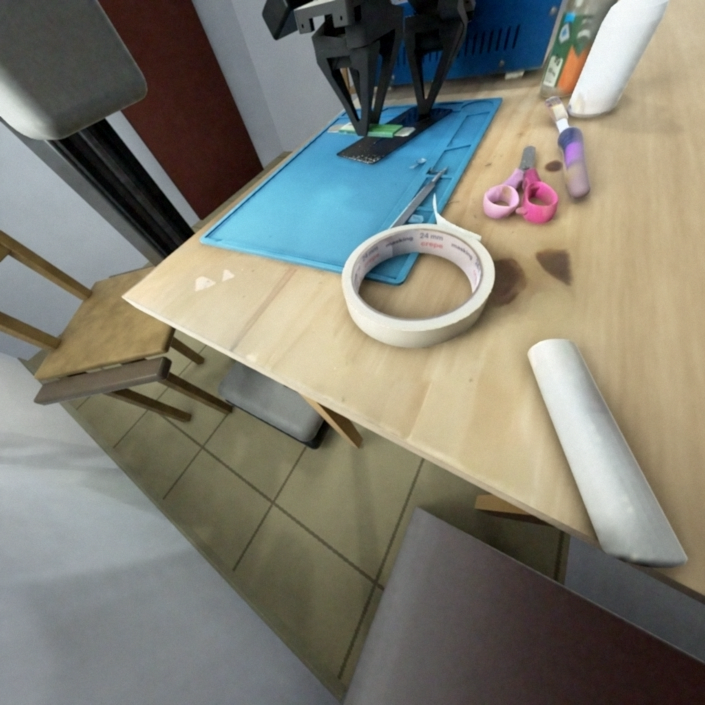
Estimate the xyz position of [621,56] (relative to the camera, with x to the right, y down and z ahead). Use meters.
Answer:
(0.251, -0.276, 0.227)

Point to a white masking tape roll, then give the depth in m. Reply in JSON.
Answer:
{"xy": [353, 274], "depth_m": 0.173}

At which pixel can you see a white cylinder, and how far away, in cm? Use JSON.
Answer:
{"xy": [607, 454], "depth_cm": 9.7}

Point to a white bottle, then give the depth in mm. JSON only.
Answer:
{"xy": [626, 39], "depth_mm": 219}

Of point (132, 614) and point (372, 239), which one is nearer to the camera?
point (372, 239)

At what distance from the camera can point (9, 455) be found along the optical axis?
2.448 feet

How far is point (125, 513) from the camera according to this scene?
79.7 cm

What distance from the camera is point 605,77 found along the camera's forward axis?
239 millimetres

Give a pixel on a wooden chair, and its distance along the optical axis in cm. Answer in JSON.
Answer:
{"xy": [138, 338], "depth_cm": 67.6}

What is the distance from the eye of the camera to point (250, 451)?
3.325ft

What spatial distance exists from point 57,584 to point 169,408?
0.62 m

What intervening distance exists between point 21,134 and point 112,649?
893 millimetres

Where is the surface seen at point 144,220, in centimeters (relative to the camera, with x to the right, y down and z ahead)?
(-41.4, -26.3, 48.5)

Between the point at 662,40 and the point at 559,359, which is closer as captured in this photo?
the point at 559,359

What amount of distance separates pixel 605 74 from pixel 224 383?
3.716ft

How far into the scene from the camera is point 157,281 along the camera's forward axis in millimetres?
257

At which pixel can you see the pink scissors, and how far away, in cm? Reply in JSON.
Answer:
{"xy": [529, 173], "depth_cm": 21.8}

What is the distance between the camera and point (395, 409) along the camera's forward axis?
14.1 cm

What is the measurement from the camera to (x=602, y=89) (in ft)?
0.81

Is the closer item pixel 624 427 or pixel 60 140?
pixel 624 427

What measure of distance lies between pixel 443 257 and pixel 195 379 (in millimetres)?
1413

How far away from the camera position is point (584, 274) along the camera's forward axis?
0.16m
